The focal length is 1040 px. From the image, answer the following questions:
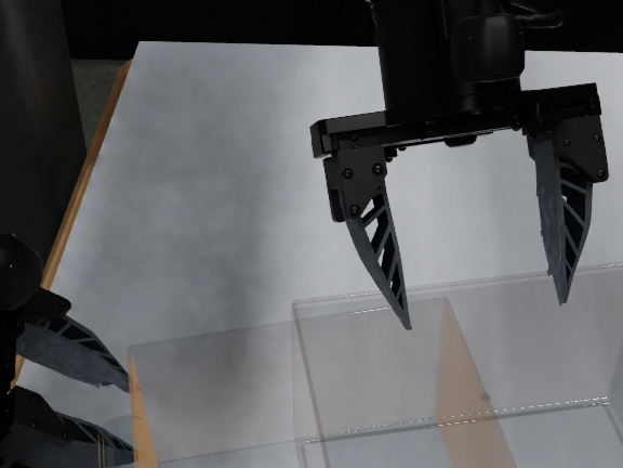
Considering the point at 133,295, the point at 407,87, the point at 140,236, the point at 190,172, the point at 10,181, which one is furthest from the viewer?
the point at 10,181

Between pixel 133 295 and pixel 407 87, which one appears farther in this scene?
pixel 133 295

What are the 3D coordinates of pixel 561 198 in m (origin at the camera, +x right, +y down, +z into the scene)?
(0.122, -0.017, 0.508)

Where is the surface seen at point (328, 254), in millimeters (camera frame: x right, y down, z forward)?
(12, 14, 724)

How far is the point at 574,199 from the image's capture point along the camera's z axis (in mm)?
522

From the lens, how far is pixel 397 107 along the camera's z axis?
1.623ft

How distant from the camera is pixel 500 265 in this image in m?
0.71

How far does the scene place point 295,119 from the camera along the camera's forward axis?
0.85 m

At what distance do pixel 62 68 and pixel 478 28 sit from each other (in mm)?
547

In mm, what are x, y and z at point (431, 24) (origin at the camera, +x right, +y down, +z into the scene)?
(55, -97, 480)

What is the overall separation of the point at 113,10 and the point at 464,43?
5.853 ft

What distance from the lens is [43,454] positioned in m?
0.50

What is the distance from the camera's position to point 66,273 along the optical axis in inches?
27.94

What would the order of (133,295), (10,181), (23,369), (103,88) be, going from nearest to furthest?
(23,369), (133,295), (10,181), (103,88)

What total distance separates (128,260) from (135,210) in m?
0.06

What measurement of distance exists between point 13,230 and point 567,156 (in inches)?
22.24

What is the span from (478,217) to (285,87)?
0.741 feet

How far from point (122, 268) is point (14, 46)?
0.685ft

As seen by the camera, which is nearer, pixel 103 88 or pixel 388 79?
pixel 388 79

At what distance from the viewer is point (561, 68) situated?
907 millimetres

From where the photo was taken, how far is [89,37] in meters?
2.17

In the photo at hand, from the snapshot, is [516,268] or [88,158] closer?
[516,268]

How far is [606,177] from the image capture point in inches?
19.85
